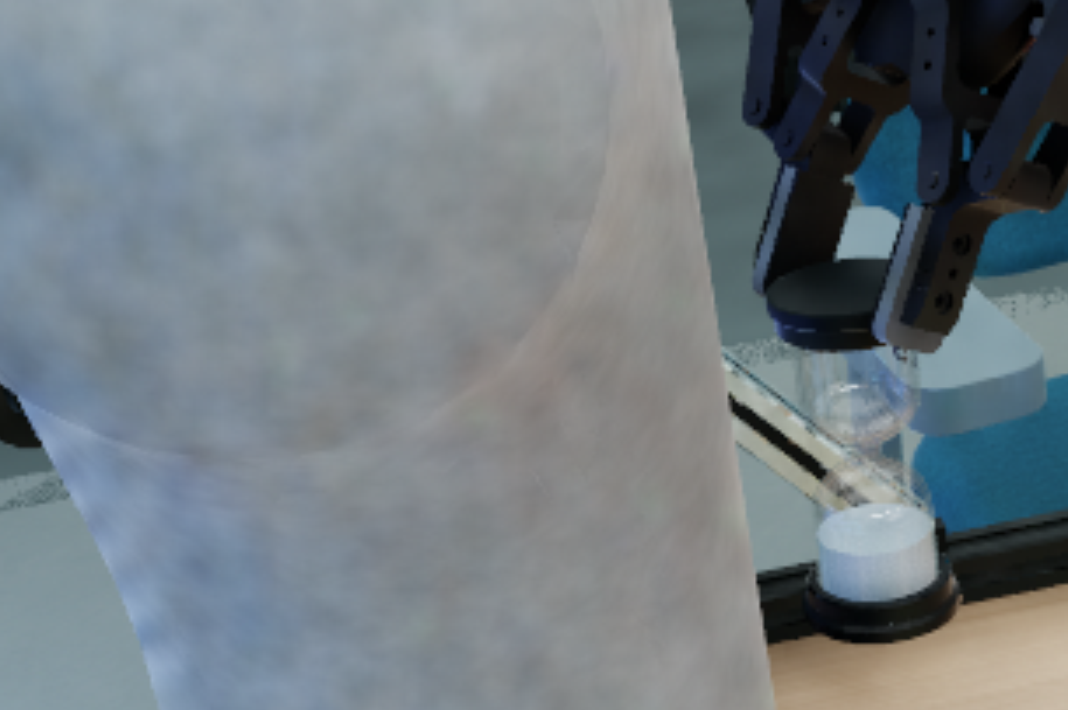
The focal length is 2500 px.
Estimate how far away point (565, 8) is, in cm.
29.1
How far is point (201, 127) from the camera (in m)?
0.277
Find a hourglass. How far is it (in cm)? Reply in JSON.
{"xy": [863, 508], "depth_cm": 70.4}
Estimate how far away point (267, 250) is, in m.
0.285
